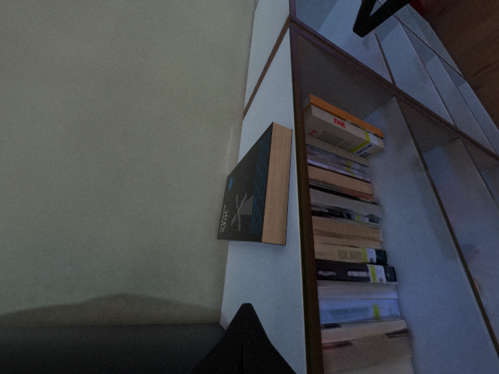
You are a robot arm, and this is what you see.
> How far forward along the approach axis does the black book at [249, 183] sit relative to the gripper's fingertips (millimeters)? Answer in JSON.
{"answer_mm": 155}
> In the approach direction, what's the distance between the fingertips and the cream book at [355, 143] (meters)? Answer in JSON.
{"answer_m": 0.313}
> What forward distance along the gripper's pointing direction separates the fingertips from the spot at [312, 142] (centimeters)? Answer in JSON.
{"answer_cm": 29.3}
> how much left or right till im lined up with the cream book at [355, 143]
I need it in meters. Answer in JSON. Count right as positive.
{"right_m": 0.231}
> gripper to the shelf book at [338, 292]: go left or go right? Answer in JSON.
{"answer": "right"}
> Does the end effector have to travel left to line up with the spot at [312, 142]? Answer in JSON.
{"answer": false}
